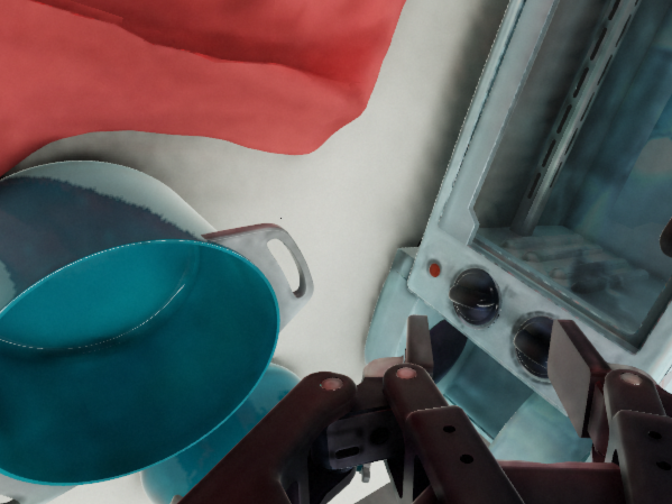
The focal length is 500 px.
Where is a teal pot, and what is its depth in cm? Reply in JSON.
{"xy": [113, 351], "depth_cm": 26.5}
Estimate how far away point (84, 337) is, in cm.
25.5
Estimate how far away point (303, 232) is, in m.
0.32
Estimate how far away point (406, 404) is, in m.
0.11
